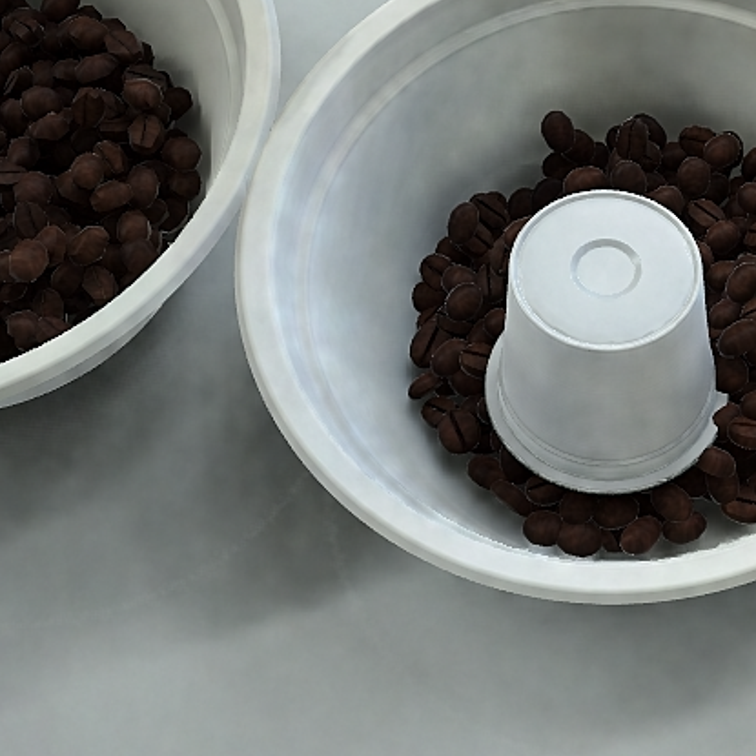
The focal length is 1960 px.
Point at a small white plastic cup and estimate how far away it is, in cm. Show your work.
Location: (574, 392)
Endpoints: (566, 197), (625, 493)
Span in pixels = √((625 - 566)² + (493 - 197)²) = 302 px
Physical span ≈ 6.3 cm
Depth = focal length · physical span / span in pixels = 1960 · 6.3 / 302 = 40.9 cm
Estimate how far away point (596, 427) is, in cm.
38.8
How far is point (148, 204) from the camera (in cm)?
43.9
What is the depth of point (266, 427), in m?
0.435
